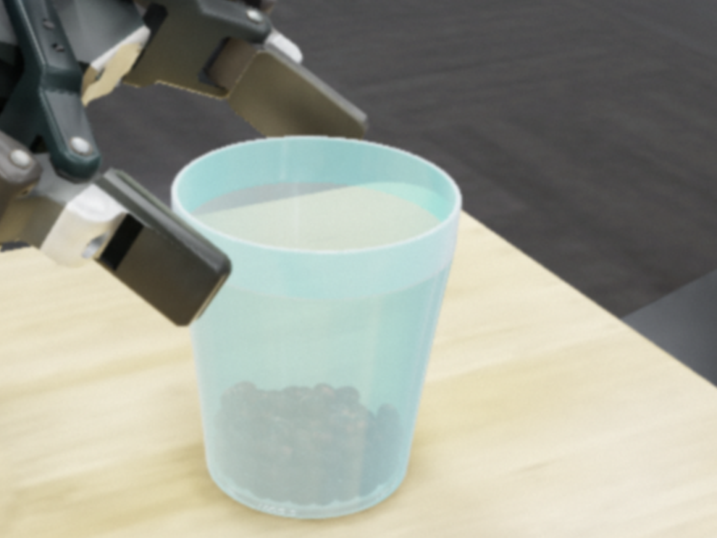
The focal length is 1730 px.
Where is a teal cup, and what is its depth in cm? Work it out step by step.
Position in the image: (318, 241)
Opposite edges: (316, 137), (316, 518)
Size in the image = 518 - 137 = 381 px
Actual size ~ 10.4 cm
Depth = focal length * actual size / size in the image = 1730 * 10.4 / 381 = 47.2 cm
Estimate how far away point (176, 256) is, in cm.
40.3
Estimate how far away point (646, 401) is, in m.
0.52
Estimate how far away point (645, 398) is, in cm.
51.6
